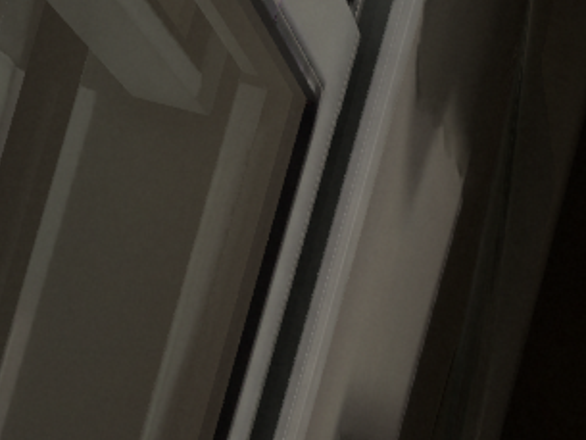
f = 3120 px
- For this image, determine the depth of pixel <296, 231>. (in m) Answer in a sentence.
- Looking through the camera, pixel <296, 231> is about 0.711m away.
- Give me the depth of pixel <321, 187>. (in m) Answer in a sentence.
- From where the picture was taken, pixel <321, 187> is about 0.735m away.
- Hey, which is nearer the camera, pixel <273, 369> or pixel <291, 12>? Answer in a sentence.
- Of pixel <273, 369> and pixel <291, 12>, the lower depth value goes to pixel <291, 12>.
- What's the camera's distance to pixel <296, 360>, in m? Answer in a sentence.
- Pixel <296, 360> sits 0.709m from the camera.
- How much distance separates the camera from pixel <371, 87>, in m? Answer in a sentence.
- Seen from the camera, pixel <371, 87> lies at a depth of 0.716m.
